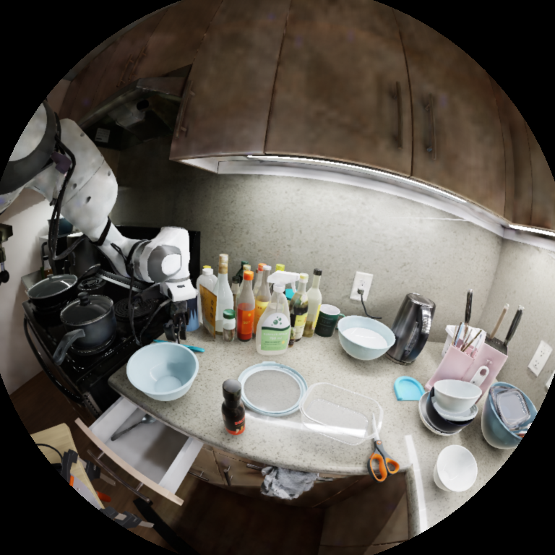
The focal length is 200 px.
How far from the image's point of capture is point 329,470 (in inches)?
10.54

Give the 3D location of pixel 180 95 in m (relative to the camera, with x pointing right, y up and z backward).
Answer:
(-0.308, 0.578, -0.400)

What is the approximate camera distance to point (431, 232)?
2.068 feet

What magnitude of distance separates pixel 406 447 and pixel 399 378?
10.13 inches

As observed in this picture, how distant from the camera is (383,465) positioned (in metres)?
0.247

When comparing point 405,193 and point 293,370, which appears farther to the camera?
point 405,193

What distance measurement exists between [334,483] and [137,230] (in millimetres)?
1260

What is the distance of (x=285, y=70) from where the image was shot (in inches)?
13.32

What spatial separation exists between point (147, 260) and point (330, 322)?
0.634 meters

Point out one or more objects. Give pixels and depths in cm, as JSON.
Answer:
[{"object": "black pot", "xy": [85, 309], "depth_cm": 38.7}, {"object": "clear plastic container", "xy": [347, 407], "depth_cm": 42.6}, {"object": "clear spray bottle", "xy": [269, 332], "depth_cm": 58.8}, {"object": "cabinet door", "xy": [214, 85], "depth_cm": 38.1}, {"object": "dark sauce bottle", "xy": [238, 416], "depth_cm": 31.0}, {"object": "light blue bowl", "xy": [160, 363], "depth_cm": 46.0}]

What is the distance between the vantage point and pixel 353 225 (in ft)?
2.302

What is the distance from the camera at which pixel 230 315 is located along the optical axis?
618mm

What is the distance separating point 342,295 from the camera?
0.785 metres

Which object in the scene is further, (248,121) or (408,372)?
(408,372)

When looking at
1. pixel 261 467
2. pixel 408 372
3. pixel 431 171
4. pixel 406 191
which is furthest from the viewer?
pixel 406 191

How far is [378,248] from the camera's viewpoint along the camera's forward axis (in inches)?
27.69

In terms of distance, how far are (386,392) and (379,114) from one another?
2.497 ft

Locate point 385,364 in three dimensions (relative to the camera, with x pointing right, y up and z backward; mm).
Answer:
(385, -311, -605)
